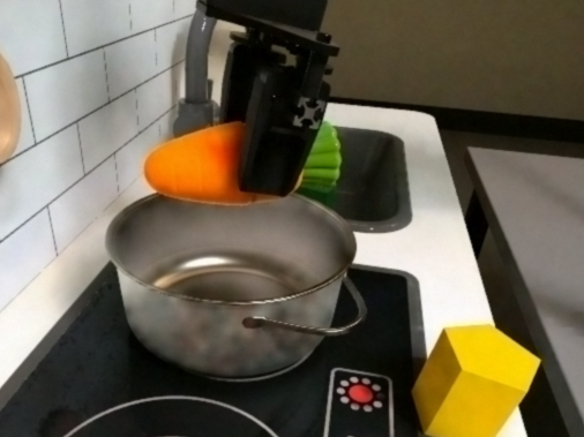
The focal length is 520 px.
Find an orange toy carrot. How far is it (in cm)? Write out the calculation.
Location: (199, 162)
Endpoints: (199, 130), (217, 203)
Size in pixels = √((217 − 199)² + (203 − 130)²) = 75 px
Physical size ≈ 3.3 cm
Depth = focal length × physical size / size in pixels = 520 × 3.3 / 75 = 22.9 cm
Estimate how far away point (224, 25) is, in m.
0.558
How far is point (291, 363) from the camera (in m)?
0.246
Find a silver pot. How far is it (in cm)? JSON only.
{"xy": [240, 314], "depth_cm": 21.4}
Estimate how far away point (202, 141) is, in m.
0.223
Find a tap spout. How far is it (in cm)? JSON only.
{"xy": [201, 30], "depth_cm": 44.2}
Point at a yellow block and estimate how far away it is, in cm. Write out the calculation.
Location: (488, 369)
Endpoints: (425, 362), (514, 409)
Size in pixels = √((514 − 425)² + (409 − 362)²) = 101 px
Physical size ≈ 3.9 cm
Depth = focal length × physical size / size in pixels = 520 × 3.9 / 101 = 20.1 cm
